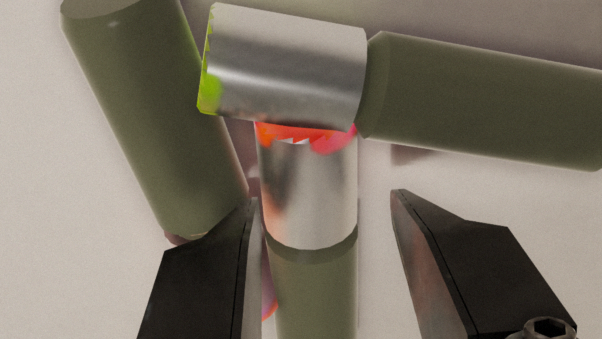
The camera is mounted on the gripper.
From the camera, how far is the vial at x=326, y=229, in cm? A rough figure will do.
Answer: 14 cm
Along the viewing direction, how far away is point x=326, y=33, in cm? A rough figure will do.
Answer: 12 cm
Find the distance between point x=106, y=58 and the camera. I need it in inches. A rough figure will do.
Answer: 4 in
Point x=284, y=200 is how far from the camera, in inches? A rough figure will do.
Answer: 5 in
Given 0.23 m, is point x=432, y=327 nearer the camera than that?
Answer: yes
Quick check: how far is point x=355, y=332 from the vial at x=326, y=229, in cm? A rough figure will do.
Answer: 4 cm
